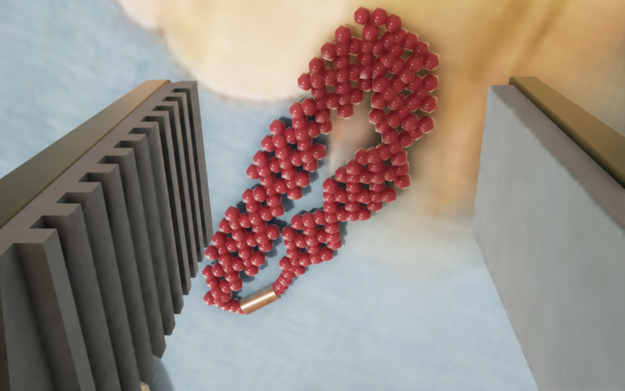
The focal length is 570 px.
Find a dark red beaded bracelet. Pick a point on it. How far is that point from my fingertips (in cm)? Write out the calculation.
Where the fingertips would meet: pixel (337, 162), depth ≈ 8.2 cm
Dark red beaded bracelet: pixel (368, 69), depth ≈ 10.9 cm
Forward = object depth − fingertip depth = 10.9 − 8.2 = 2.7 cm
Right of the fingertips ≈ 0.7 cm
Down from the fingertips ≈ -1.9 cm
Distance = √(forward² + right² + down²) = √(2.7² + 0.7² + (-1.9)²) = 3.4 cm
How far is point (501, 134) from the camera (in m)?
0.069
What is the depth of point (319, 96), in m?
0.111
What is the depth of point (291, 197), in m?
0.119
